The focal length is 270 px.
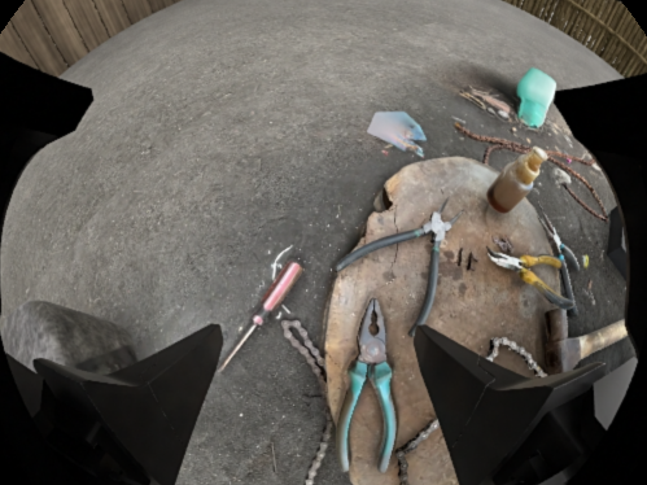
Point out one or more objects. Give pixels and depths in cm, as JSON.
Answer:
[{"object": "brownish bottle", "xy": [502, 199], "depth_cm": 25.5}, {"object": "teal handled pliers", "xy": [367, 343], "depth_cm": 21.3}, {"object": "red handled screwdriver", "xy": [280, 284], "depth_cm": 28.0}, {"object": "plastic scrap", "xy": [388, 126], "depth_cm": 39.7}, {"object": "silver bicycle chain", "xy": [320, 455], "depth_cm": 21.2}, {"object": "dark grey handled pliers", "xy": [438, 227], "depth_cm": 26.0}]

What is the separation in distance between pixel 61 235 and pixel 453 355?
67.0 centimetres

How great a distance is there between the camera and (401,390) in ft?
0.671

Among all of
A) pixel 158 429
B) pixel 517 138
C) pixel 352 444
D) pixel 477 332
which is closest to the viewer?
pixel 158 429

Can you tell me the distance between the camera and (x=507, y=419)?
0.046m

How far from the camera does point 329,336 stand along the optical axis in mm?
228

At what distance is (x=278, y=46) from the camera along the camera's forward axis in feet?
2.073

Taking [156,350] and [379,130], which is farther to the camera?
[379,130]

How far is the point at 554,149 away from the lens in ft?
1.393

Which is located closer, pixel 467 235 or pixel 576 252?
pixel 467 235

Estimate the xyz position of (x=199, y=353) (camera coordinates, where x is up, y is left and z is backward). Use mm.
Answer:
(-42, 47, -86)

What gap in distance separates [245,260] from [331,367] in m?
0.166

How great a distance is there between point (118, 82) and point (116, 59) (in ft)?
1.518

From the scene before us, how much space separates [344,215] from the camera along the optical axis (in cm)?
33.3

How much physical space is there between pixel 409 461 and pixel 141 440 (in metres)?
0.231

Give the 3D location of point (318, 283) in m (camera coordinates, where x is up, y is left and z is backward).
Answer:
(-0.047, 0.006, -0.300)

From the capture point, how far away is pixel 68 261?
341 mm

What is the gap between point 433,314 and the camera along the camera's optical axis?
0.762 ft
